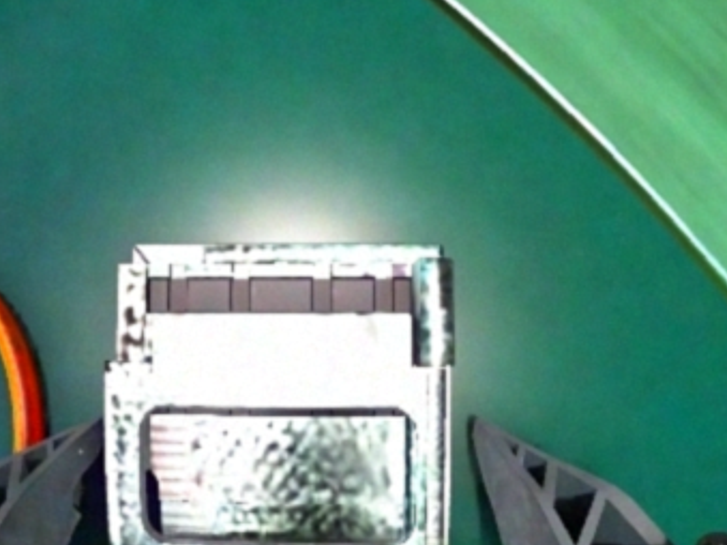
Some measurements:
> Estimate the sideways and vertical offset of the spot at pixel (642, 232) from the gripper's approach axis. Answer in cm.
9.1 cm right and 3.4 cm up.
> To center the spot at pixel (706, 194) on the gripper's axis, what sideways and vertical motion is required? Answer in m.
0.114 m right and 0.044 m up.
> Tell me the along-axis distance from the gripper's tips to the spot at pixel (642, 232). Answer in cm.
~3.5 cm.
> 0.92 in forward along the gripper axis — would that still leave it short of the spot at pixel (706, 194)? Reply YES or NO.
YES.
